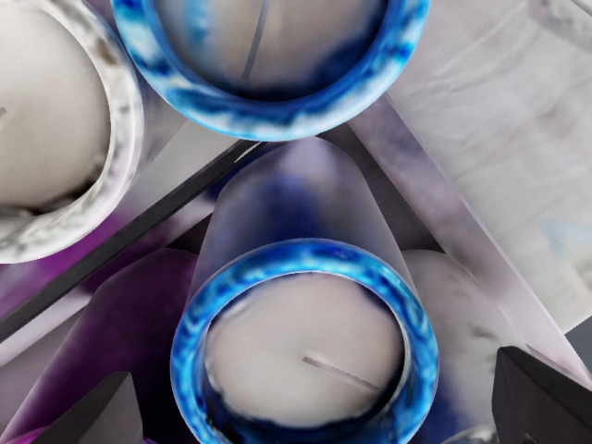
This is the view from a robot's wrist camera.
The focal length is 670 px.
The spot at pixel (506,257) is how far from the camera? Report lengths in m. -> 0.197
depth from camera for the spot at pixel (103,207)
Report lengths in m. -> 0.114
Length of the straight line joining the blue candle at (341,289) and the spot at pixel (409,283)? Report lengths in m. -> 0.013
I need the actual distance from the spot at pixel (145,162) to the spot at pixel (274,82), not the on-screen one. Report lengths in m. -> 0.031
Distance of the blue candle at (341,289) from the lens? Report lengths in m. -> 0.127
How much distance separates the camera from the spot at pixel (274,82)? Report lengths in m. -> 0.117
which is deeper the spot at pixel (13,269) or the spot at pixel (267,393) -> spot at pixel (13,269)
How far back from the lens is the spot at pixel (145,162)? Report lengths in m. -> 0.130
